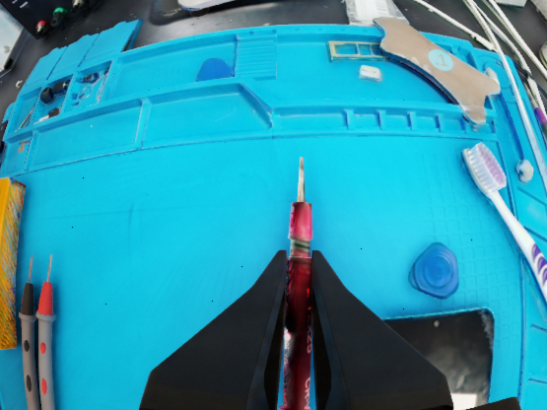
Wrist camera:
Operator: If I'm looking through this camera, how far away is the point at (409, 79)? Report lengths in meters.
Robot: Somewhere near 0.160 meters.
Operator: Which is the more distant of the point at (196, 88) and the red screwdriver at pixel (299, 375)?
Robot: It's the point at (196, 88).
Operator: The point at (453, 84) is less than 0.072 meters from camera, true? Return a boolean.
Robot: False
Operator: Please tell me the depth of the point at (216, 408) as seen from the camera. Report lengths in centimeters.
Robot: I'd say 3.8 centimeters.
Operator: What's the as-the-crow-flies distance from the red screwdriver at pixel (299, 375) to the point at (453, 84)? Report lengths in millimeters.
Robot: About 181 millimeters.
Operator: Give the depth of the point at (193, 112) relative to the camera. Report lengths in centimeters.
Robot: It's 16.5 centimeters away.
